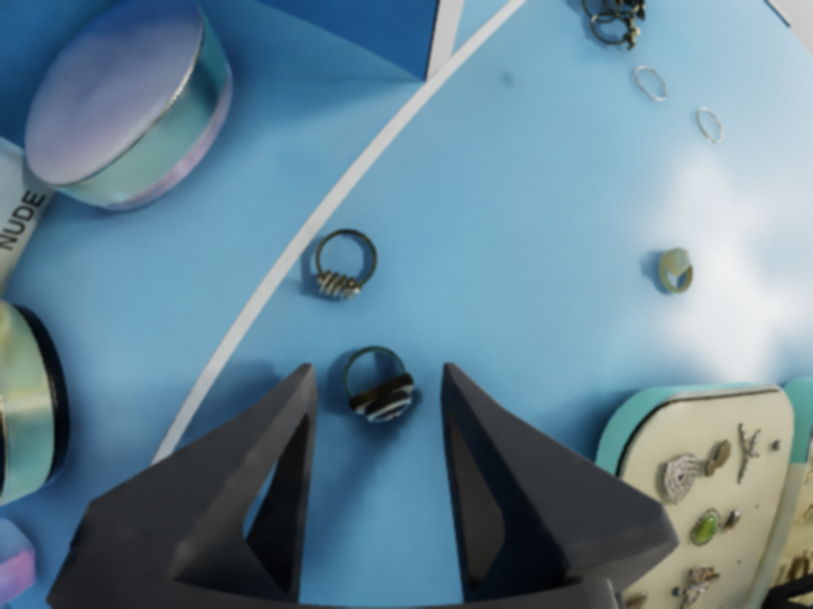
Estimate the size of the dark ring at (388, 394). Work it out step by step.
Physical size ≈ 2.3 cm
Opposite edges: (368, 345), (388, 418)
Size in the image = √((388 − 368)² + (418 − 345)²) = 76 px
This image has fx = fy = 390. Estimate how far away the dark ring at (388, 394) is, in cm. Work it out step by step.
Depth = focal length × physical size ÷ size in the image = 390 × 2.3 ÷ 76 = 11.8 cm
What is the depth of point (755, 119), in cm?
14.1
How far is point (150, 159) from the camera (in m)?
0.083
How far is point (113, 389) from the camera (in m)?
0.100
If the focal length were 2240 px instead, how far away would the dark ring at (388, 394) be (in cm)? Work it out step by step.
Depth = focal length × physical size ÷ size in the image = 2240 × 2.3 ÷ 76 = 67.8 cm
